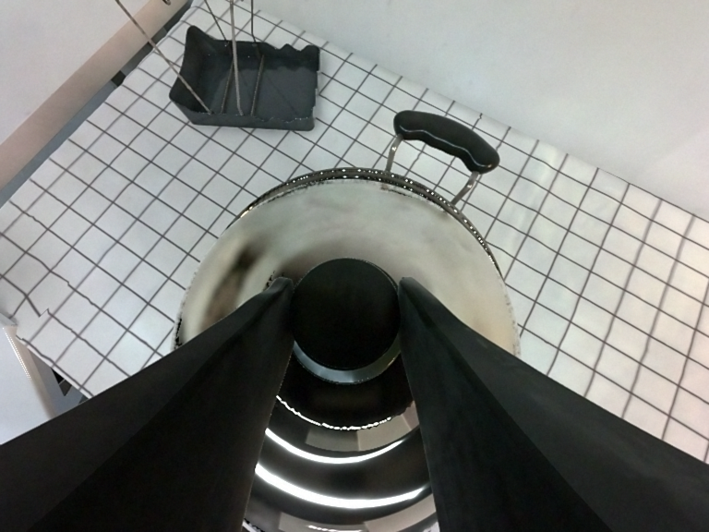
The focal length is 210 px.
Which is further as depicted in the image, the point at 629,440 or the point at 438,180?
the point at 438,180

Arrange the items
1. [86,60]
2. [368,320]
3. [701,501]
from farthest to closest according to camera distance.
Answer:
[86,60]
[368,320]
[701,501]

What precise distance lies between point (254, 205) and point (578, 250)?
0.41m

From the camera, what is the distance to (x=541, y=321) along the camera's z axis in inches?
10.61

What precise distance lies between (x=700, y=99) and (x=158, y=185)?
0.65 m

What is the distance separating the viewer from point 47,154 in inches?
42.49

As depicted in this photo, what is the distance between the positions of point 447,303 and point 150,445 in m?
0.10

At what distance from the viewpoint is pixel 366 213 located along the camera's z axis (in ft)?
0.39

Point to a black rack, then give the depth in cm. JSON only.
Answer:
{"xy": [270, 90], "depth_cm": 33.4}

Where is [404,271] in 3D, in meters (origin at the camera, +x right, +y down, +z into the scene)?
(0.024, 0.002, 0.101)

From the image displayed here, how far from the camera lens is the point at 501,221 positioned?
0.972 feet

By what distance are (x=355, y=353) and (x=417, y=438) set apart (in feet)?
0.19

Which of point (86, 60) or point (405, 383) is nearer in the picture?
point (405, 383)

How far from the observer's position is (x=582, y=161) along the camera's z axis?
0.31 m

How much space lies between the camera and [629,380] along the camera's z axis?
257 mm

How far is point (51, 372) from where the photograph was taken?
0.29 metres

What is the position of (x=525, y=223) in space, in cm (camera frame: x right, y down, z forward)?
(24.3, -6.0, 29.5)

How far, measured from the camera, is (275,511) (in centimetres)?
8.1
